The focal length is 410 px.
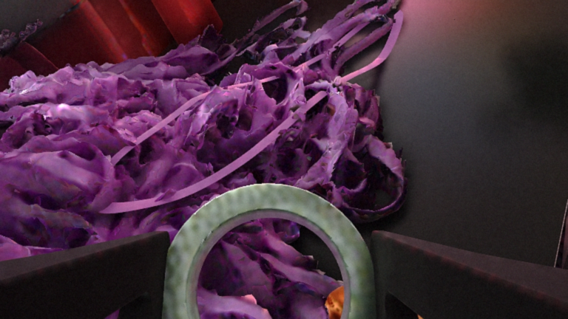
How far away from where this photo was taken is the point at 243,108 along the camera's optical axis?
0.30m

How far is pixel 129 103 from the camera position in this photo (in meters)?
0.34

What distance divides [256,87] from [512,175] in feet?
0.61

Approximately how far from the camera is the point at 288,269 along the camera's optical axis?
0.733 feet

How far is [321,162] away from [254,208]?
0.555 ft

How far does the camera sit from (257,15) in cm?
53.1

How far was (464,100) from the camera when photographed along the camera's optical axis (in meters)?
0.28

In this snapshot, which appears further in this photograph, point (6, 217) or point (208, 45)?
point (208, 45)

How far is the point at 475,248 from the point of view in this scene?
0.689ft

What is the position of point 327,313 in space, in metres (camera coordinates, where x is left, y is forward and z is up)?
(-0.021, 0.205, -0.076)

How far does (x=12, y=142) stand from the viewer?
0.28 metres

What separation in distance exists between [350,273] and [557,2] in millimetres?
337

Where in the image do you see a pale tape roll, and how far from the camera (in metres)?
[191, 240], 0.088 metres

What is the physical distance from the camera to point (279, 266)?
0.22 m

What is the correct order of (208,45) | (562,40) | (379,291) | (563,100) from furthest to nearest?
(208,45)
(562,40)
(563,100)
(379,291)

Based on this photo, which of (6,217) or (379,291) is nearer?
(379,291)

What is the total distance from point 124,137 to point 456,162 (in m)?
0.21

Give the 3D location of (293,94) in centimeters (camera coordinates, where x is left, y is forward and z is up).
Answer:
(-0.7, 30.3, 4.8)
